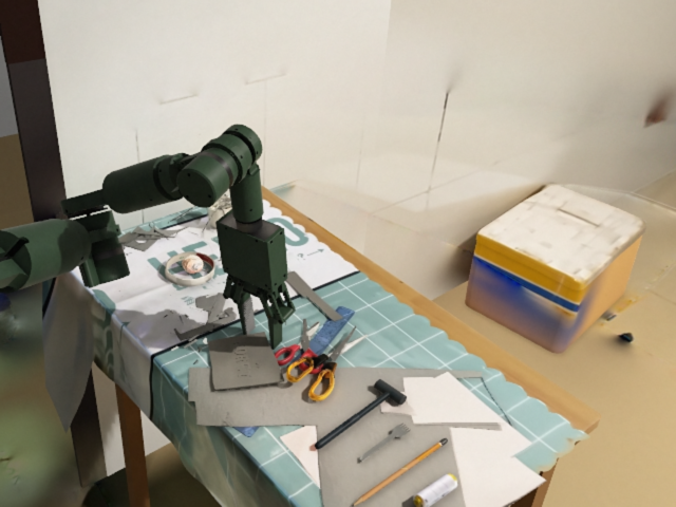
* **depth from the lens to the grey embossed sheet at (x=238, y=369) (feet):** 4
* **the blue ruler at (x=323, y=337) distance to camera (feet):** 4
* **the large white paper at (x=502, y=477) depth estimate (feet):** 3
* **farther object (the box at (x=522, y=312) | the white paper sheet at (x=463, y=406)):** box
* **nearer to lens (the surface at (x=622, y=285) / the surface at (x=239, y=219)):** surface at (x=239, y=219)
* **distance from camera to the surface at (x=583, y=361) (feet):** 8
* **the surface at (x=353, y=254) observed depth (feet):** 5
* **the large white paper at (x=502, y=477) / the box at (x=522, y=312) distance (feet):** 5
